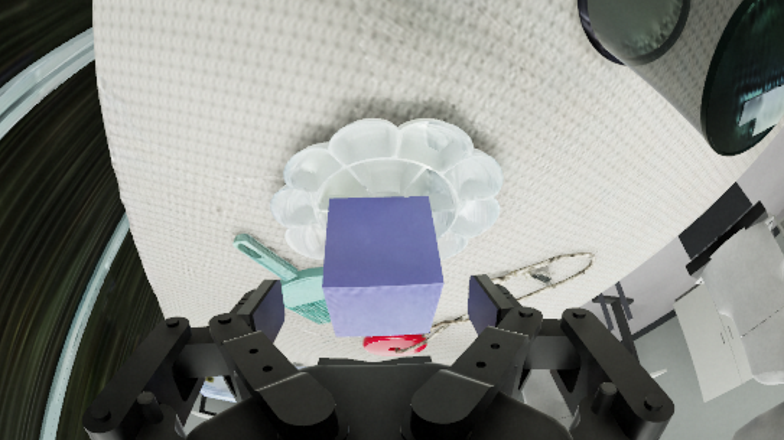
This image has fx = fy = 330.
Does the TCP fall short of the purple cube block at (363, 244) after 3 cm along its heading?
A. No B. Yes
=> B
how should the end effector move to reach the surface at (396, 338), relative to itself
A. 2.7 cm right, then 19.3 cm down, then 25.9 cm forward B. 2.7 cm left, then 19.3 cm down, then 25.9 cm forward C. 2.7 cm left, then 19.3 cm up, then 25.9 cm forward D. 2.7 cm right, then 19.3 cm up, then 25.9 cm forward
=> A
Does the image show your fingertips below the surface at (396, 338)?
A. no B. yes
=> A
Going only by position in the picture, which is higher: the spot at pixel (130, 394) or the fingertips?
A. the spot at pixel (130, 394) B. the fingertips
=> B
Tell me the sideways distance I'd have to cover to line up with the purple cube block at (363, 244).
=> 0.7 cm left
